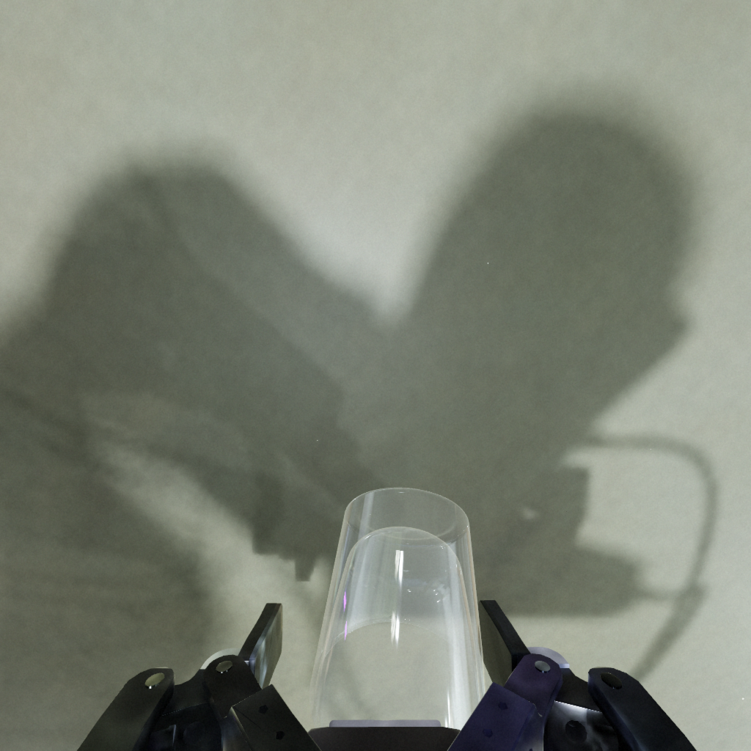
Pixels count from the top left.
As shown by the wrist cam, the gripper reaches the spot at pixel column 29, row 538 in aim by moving up.
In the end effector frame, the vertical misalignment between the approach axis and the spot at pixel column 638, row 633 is one inch down.
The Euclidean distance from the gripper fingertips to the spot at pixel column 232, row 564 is three inches.
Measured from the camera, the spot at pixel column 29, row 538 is seven inches away.
